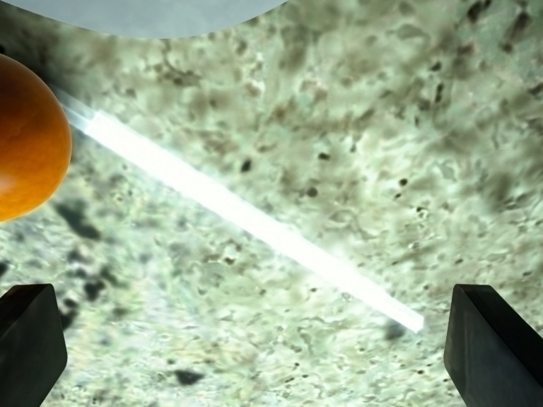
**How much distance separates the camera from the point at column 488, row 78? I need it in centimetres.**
about 17.7 cm

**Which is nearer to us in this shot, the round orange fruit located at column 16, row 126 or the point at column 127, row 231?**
the round orange fruit located at column 16, row 126

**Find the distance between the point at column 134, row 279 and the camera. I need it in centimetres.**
about 22.1 cm

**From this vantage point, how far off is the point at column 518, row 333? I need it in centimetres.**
about 7.5 cm

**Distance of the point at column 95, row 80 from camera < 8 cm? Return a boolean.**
false

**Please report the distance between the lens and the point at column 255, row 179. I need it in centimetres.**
about 19.5 cm

